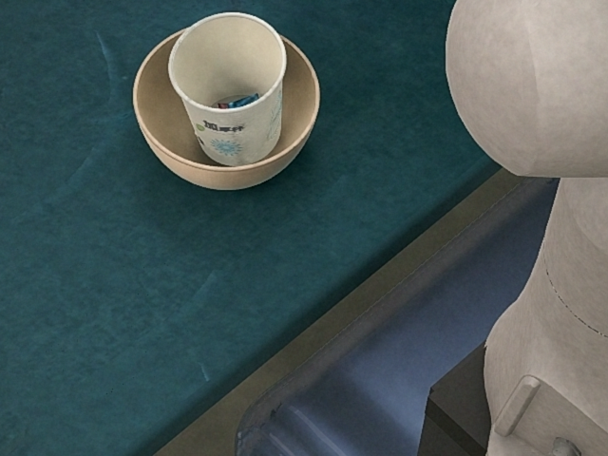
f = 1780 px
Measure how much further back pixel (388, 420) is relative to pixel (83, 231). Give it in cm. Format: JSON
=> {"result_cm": 33.0}
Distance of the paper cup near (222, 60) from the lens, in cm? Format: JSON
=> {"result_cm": 113.2}
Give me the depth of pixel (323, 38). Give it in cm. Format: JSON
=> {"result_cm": 120.7}
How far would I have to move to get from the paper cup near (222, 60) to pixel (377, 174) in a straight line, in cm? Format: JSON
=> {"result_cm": 12.4}
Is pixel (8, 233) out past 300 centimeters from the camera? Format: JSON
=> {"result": false}
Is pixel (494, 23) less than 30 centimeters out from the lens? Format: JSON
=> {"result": false}
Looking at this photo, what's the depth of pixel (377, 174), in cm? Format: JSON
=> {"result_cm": 114.8}
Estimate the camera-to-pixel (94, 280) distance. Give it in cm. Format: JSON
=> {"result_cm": 109.8}
